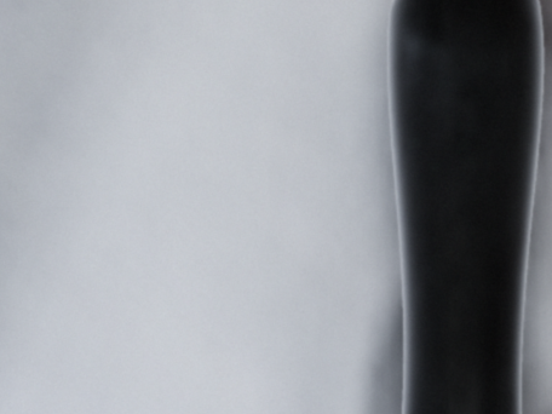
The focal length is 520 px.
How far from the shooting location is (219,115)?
0.423 feet

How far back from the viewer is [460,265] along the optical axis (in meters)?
0.085

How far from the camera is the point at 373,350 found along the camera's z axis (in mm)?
113

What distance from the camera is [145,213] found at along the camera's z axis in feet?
0.429

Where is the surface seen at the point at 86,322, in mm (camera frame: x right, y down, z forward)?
(-40, 26, 131)

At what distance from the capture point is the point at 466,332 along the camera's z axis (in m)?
0.084

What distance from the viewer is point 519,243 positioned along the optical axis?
0.086 metres

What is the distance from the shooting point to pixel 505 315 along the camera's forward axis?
8.4 centimetres

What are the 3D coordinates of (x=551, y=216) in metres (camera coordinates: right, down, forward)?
(0.062, 0.002, 0.106)

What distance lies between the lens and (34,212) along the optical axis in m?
0.138

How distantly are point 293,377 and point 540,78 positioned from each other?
0.082 meters

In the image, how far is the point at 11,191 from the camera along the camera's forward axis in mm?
140

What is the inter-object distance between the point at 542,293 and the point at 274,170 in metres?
0.067

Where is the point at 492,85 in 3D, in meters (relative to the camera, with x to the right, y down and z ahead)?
(0.039, -0.022, 0.087)

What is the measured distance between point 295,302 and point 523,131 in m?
0.062

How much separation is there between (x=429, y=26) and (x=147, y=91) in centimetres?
7.0

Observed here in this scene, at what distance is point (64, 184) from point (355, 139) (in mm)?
68
